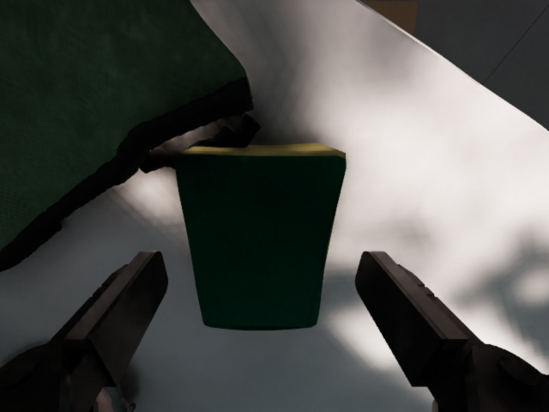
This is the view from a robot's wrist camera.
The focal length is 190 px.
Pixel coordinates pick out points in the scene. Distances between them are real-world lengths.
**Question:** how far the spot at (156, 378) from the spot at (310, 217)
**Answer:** The segment joining the spot at (156, 378) and the spot at (310, 217) has a length of 23.0 centimetres.

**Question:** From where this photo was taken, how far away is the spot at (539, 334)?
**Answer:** Looking through the camera, the spot at (539, 334) is about 18.6 centimetres away.

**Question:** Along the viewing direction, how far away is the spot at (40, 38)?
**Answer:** The range from the camera to the spot at (40, 38) is 5.9 centimetres.

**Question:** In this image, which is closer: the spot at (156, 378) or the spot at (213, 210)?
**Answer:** Of the two, the spot at (156, 378) and the spot at (213, 210), the one nearest the camera is the spot at (213, 210).

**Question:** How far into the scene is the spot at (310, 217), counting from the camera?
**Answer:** The spot at (310, 217) has a depth from the camera of 8.3 centimetres.

